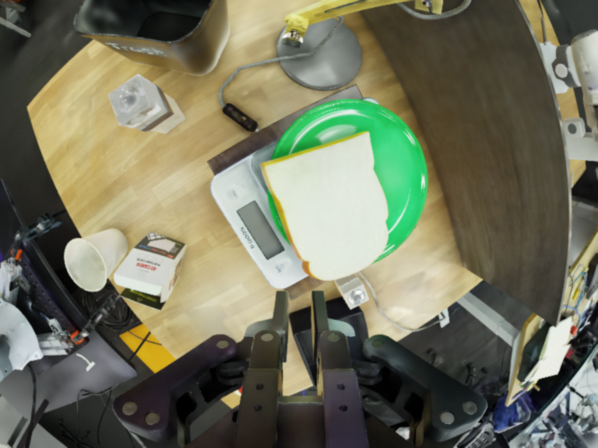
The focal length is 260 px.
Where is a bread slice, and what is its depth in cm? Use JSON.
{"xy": [337, 214], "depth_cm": 23.9}
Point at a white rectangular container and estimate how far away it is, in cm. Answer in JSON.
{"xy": [347, 290], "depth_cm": 41.4}
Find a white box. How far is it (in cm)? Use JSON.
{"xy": [140, 278], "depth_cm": 29.2}
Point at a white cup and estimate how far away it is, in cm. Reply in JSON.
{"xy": [82, 260], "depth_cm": 33.3}
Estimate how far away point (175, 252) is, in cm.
38.1
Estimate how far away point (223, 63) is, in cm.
35.8
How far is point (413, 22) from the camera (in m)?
0.275
